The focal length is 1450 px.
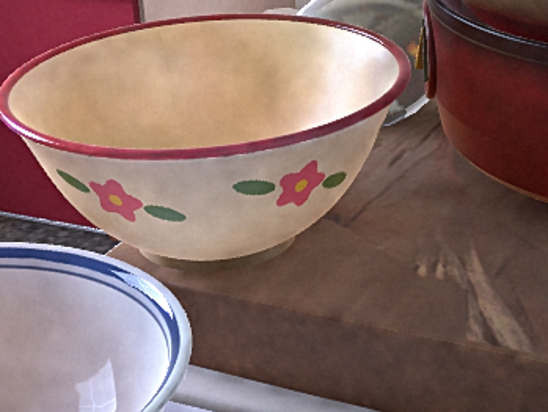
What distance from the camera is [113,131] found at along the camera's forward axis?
70.7 centimetres

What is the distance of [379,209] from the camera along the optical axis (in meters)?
0.695

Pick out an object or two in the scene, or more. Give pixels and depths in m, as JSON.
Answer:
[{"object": "bowl", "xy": [259, 143], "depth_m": 0.566}]

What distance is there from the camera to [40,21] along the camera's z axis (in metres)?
2.421

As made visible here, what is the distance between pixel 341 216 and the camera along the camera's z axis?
691 mm

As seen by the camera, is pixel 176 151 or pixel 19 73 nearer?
pixel 176 151

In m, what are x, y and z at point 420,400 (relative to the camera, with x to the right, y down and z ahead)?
(0.060, 0.079, 0.596)

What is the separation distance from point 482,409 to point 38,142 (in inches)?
8.25

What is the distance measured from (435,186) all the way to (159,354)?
0.206m

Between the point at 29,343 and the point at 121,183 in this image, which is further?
the point at 29,343

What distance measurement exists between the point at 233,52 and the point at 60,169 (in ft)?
0.500

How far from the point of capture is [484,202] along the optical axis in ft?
2.282

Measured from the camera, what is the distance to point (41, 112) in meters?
0.669

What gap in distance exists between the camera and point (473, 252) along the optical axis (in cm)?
64.7

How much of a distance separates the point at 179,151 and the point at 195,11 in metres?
1.946

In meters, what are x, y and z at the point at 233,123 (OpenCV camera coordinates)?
(-0.020, -0.041, 0.724)

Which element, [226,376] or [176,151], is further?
[226,376]

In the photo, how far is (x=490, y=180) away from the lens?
0.719m
